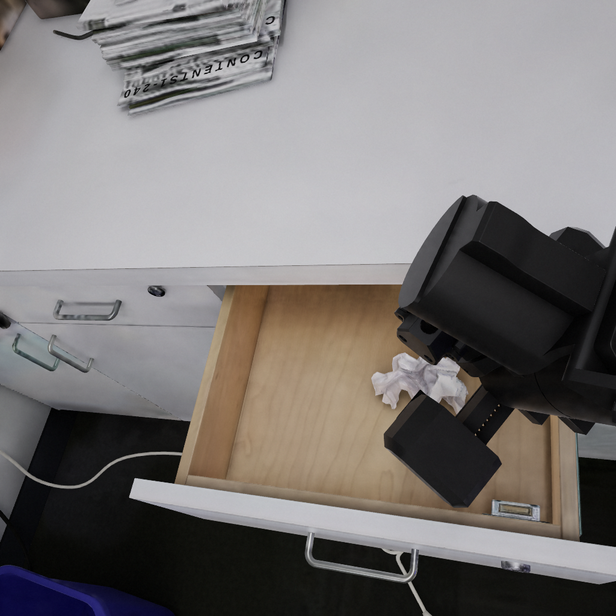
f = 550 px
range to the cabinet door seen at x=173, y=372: 1.001 meters.
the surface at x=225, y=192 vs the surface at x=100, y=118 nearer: The surface at x=225, y=192.
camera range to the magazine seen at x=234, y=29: 0.654 meters.
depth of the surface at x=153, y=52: 0.699 meters.
